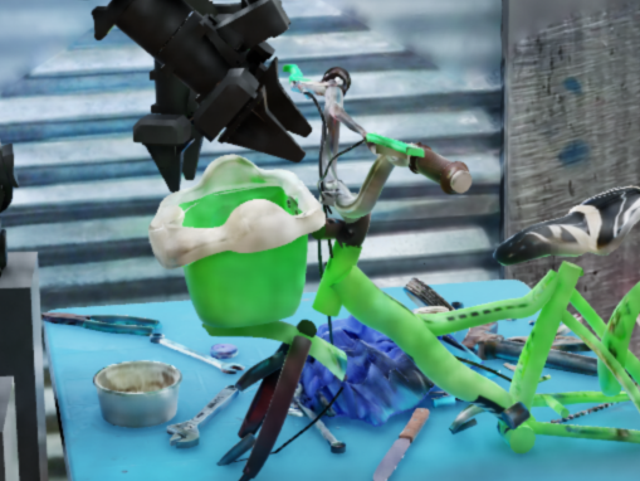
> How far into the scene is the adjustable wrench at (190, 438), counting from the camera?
Approx. 6 ft.
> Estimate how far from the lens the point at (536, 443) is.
Approx. 6 ft.
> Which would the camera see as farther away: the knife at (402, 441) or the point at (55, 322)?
The point at (55, 322).
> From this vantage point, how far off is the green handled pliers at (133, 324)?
Approx. 8 ft.
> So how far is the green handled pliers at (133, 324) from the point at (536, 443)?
Approx. 2 ft.
